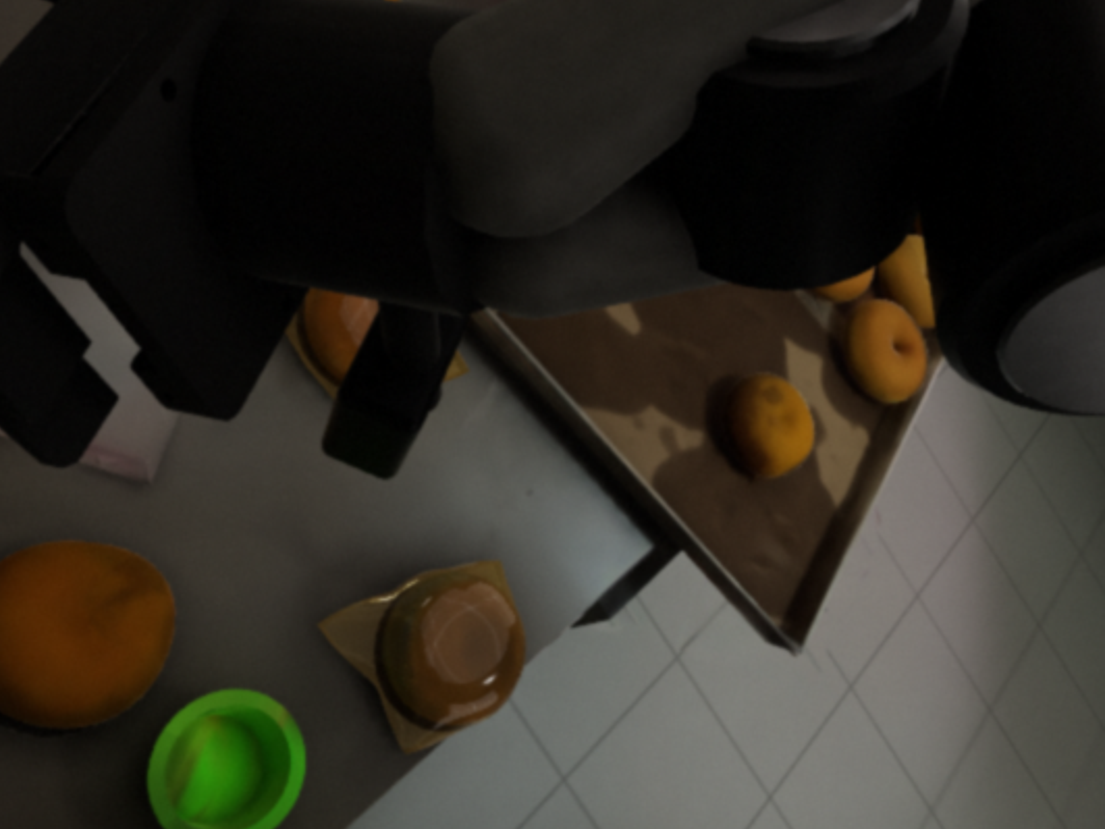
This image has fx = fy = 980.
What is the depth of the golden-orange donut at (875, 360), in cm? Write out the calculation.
Physical size ≈ 9.0 cm
Edges: (862, 303), (909, 397)
Apparent size = √((909 - 862)² + (397 - 303)²) = 105 px
Distance from the camera = focal length · physical size / apparent size = 980 · 9.0 / 105 = 84.0 cm
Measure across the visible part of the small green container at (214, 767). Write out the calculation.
Physical size ≈ 7.0 cm
Edges: (147, 770), (305, 770)
Apparent size = 305 - 147 = 158 px
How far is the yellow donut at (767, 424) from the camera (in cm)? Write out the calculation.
Physical size ≈ 7.8 cm
Edges: (731, 387), (804, 461)
Apparent size = √((804 - 731)² + (461 - 387)²) = 104 px
Distance from the camera = focal length · physical size / apparent size = 980 · 7.8 / 104 = 73.5 cm
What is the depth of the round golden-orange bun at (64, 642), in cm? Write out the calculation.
Physical size ≈ 9.1 cm
Edges: (53, 737), (77, 540)
Apparent size = √((77 - 53)² + (737 - 540)²) = 198 px
Distance from the camera = focal length · physical size / apparent size = 980 · 9.1 / 198 = 45.0 cm
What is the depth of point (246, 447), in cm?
54.3
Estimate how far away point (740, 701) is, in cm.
165.8
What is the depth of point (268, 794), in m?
0.476
